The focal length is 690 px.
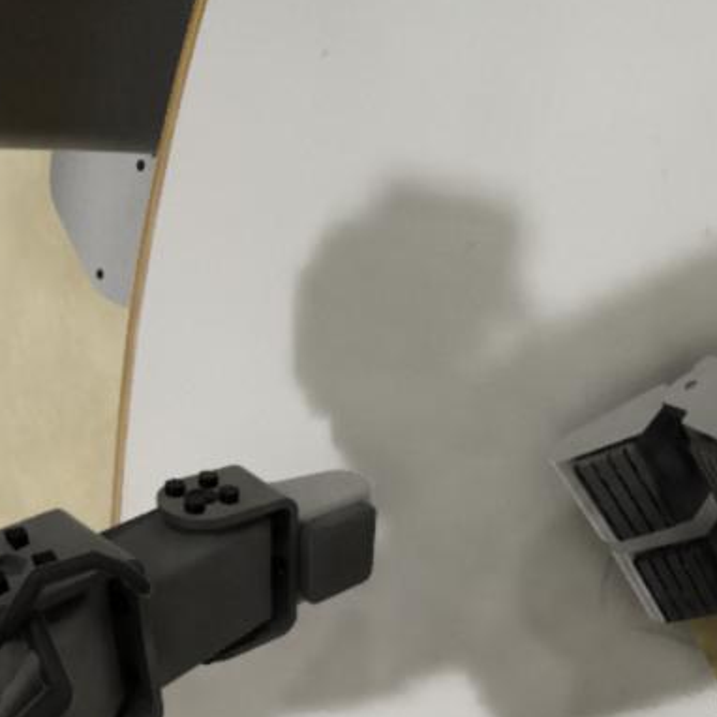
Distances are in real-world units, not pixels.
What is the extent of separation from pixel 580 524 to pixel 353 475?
59 mm

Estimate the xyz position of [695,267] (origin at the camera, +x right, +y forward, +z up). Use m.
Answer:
(0.073, 0.136, 0.019)

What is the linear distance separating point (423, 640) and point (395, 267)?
4.18 inches

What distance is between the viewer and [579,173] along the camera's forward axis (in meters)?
0.143

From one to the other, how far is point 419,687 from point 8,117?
37.6 cm

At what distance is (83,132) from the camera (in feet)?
1.397

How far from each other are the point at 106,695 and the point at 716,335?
0.140 metres

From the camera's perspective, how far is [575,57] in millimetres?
138

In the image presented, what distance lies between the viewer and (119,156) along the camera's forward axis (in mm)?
739

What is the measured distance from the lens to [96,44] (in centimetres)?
40.8

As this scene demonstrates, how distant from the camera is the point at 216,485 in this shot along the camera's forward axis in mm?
126

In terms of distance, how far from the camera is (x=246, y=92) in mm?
175

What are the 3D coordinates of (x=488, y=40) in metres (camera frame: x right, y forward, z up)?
(0.029, 0.145, 0.073)

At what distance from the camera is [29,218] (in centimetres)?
140.0

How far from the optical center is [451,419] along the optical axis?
0.554 feet

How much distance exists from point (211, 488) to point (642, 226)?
10.5cm

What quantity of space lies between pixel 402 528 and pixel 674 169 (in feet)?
0.373

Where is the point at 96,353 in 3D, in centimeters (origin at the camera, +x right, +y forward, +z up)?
(-54.8, 137.7, 0.5)
